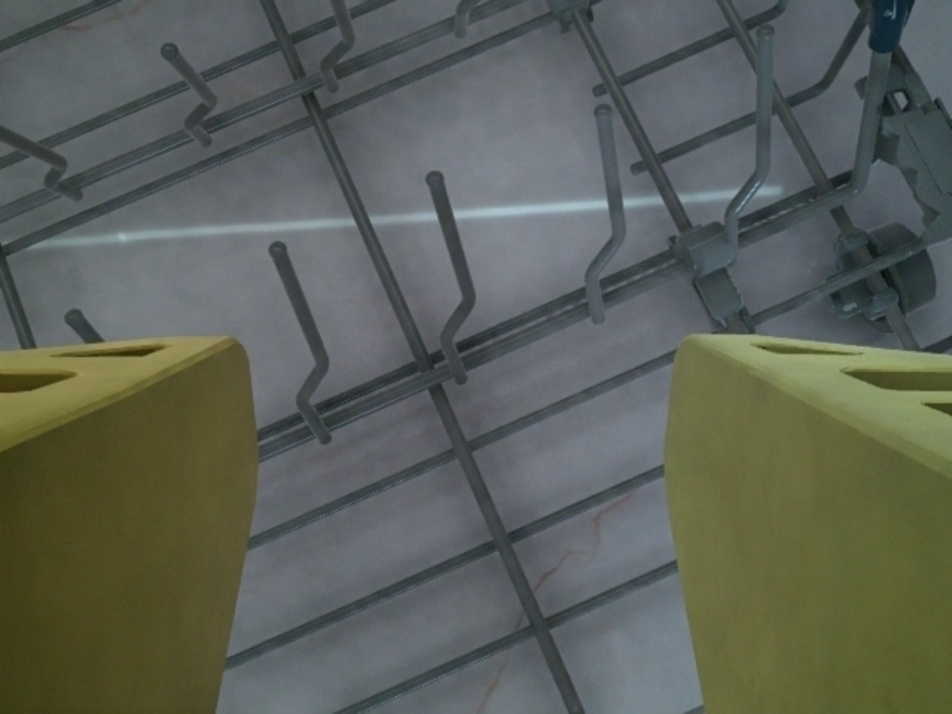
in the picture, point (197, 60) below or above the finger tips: above
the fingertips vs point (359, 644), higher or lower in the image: higher
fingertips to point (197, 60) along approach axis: 315mm
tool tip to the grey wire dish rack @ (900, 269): 268mm
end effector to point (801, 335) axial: 237mm
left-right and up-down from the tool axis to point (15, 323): left by 139mm and down by 101mm
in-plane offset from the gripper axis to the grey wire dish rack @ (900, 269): right by 129mm and down by 84mm
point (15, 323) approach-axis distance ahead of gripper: 217mm
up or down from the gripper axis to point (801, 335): down
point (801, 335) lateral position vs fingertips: right by 108mm
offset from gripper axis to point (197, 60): left by 99mm and down by 44mm
